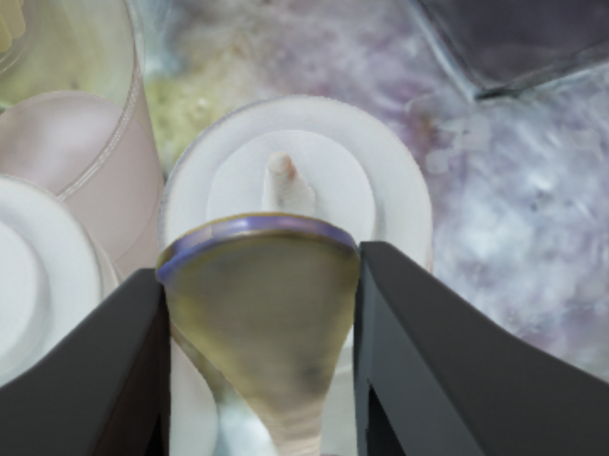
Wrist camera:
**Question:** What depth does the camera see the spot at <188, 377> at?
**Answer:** approximately 43 centimetres

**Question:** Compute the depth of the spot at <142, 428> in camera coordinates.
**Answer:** approximately 11 centimetres

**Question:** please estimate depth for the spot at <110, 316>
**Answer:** approximately 11 centimetres

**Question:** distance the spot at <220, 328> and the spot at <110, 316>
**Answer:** approximately 3 centimetres

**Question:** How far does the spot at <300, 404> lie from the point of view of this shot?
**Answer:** approximately 18 centimetres

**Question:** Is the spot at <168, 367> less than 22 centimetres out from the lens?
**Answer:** yes

